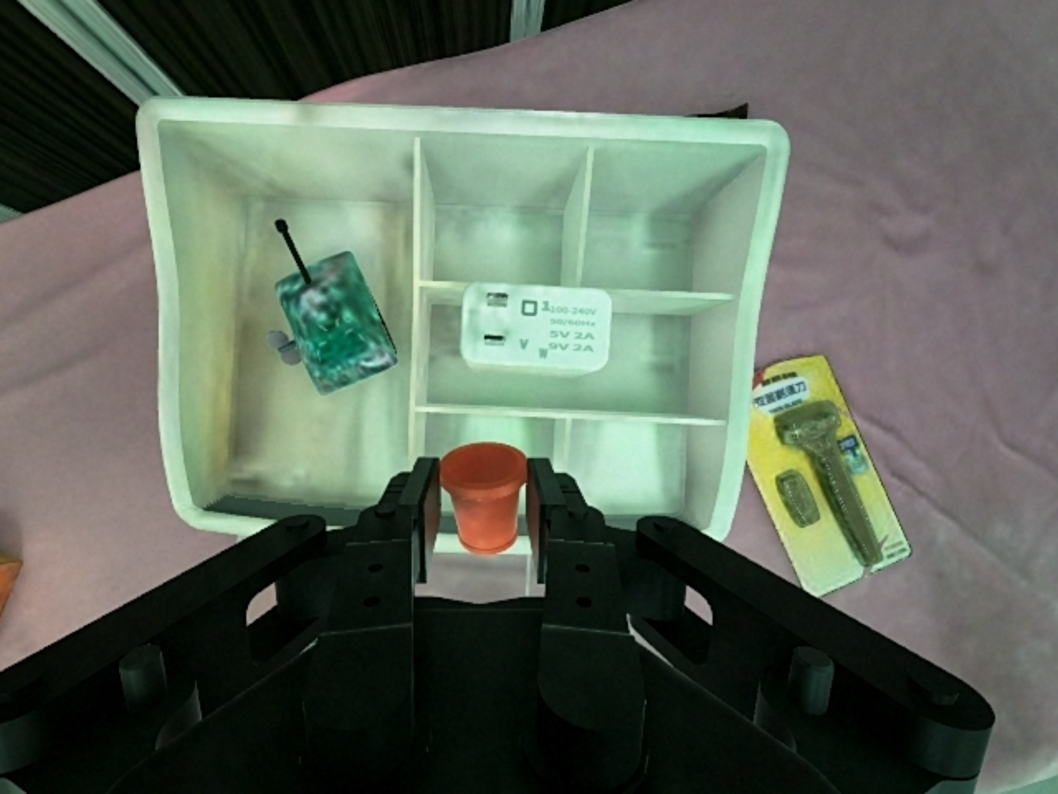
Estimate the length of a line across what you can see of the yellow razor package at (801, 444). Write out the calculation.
True size: about 18.9 cm
Edges: (767, 367), (860, 578)
Size in the image = sqrt((860 - 767)^2 + (578 - 367)^2) = 231 px
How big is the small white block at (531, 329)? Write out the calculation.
True size: about 4.9 cm
Edges: (461, 325), (609, 335)
Size in the image = sqrt((609 - 461)^2 + (335 - 325)^2) = 148 px
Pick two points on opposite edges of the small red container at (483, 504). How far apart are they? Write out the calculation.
True size: about 3.8 cm
Edges: (483, 442), (483, 555)
Size in the image = 555 - 442 = 113 px
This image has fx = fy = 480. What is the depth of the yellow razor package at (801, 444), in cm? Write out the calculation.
Depth = focal length * true size / size in the image = 480 * 18.9 / 231 = 39.3 cm
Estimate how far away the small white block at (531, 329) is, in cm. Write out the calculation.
Depth = focal length * true size / size in the image = 480 * 4.9 / 148 = 15.9 cm
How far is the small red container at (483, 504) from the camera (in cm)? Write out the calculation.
Depth = focal length * true size / size in the image = 480 * 3.8 / 113 = 16.1 cm
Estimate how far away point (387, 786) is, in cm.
5.1
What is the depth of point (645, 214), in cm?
20.7
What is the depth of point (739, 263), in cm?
17.0
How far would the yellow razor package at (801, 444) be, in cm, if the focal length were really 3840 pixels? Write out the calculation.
Depth = focal length * true size / size in the image = 3840 * 18.9 / 231 = 314.2 cm
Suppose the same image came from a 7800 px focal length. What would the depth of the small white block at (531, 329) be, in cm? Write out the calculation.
Depth = focal length * true size / size in the image = 7800 * 4.9 / 148 = 258.2 cm
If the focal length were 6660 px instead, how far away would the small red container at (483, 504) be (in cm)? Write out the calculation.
Depth = focal length * true size / size in the image = 6660 * 3.8 / 113 = 224.0 cm
